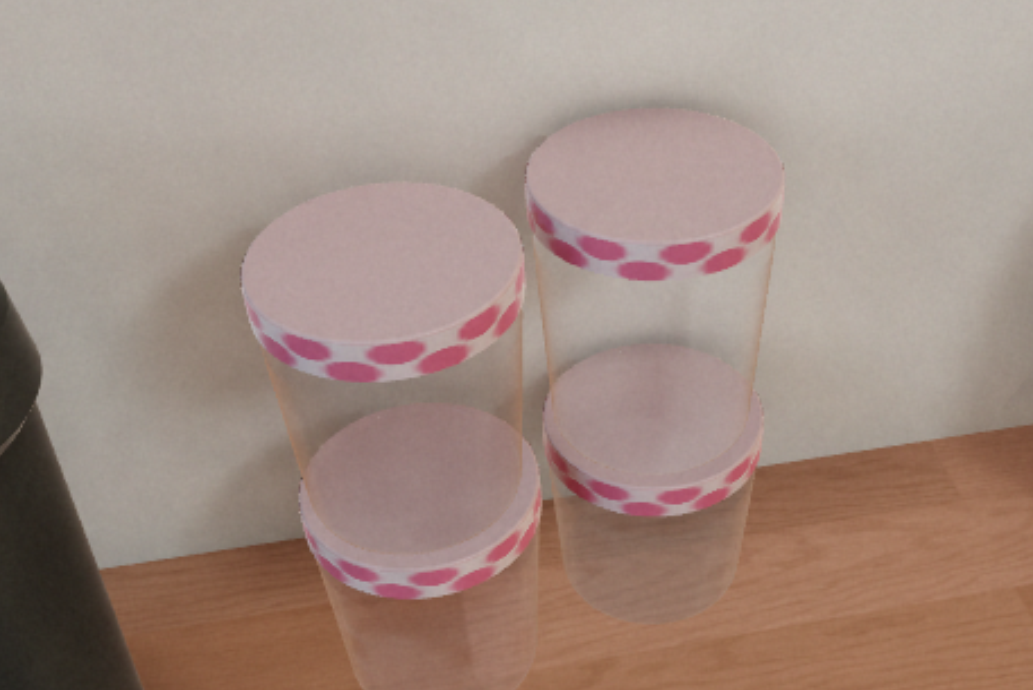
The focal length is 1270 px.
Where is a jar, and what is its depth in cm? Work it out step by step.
Location: (609, 546)
Edges: (553, 508), (747, 506)
Size in pixels = √((747 - 553)² + (508 - 506)²) = 194 px
Actual size ≈ 7.5 cm
Depth = focal length × actual size / size in pixels = 1270 × 7.5 / 194 = 49.1 cm
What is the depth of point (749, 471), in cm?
47.3
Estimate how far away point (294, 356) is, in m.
0.359
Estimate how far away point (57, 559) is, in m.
0.381
